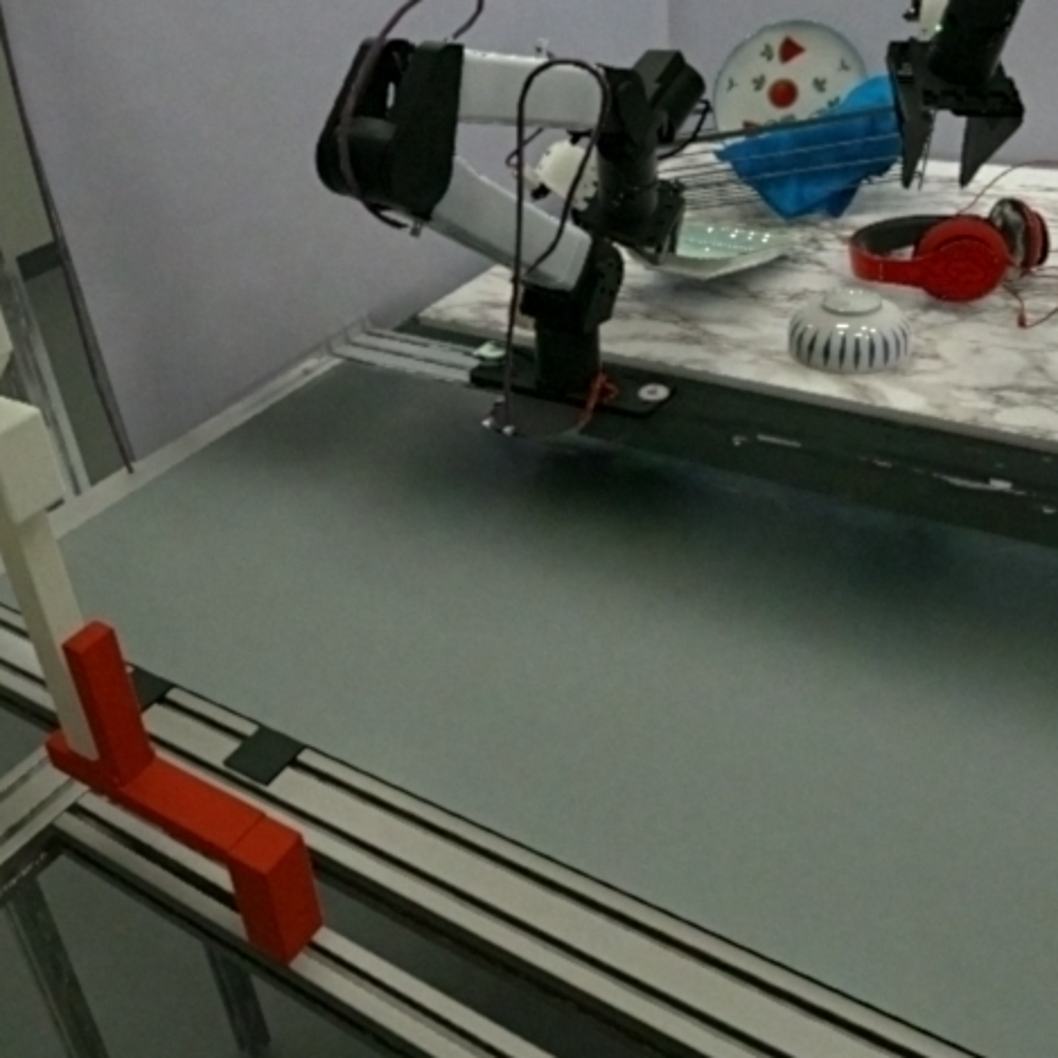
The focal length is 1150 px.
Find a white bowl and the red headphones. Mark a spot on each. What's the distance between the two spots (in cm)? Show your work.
White bowl: pixel (856, 344), depth ≈ 106.3 cm
Red headphones: pixel (939, 267), depth ≈ 115.2 cm
Difference in the image plane ≈ 14.3 cm
Depth difference = 115.2 − 106.3 = 8.9 cm
Total distance = √(difference in the image plane² + depth difference²) = √(14.3² + 8.9²) = 16.8 cm
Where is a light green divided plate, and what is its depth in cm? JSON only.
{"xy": [741, 247], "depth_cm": 131.2}
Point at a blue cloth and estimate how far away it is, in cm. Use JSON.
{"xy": [790, 192], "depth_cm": 141.9}
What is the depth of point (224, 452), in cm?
107.6
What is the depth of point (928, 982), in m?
0.542
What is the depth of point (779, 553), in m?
0.844
